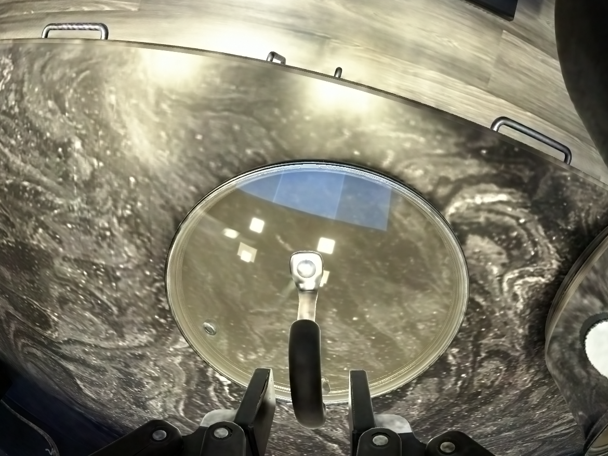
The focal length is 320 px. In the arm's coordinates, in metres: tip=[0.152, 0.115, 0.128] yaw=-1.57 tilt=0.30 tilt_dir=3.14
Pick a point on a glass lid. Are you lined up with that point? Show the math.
Glass lid: at (293, 307)
Spot straight below the gripper: (314, 338)
Error right in the picture: about -0.009 m
Error up in the picture: about 0.019 m
Picture right, in the arm's axes = (cos(yaw), sin(yaw)) = (cos(-1.57), sin(-1.57)) = (0.001, -1.000)
Picture up, in the arm's axes = (-sin(yaw), cos(yaw)) = (1.000, 0.001)
Move = error right * picture right + error up * picture up = -0.009 * (0.001, -1.000) + 0.019 * (1.000, 0.001) = (0.019, 0.009) m
Target = tip + move = (0.152, 0.115) + (0.019, 0.009) = (0.171, 0.124) m
Length of the move = sqrt(0.019^2 + 0.009^2) = 0.021 m
Lined up (within 0.02 m)? 0.021 >= 0.02, so no
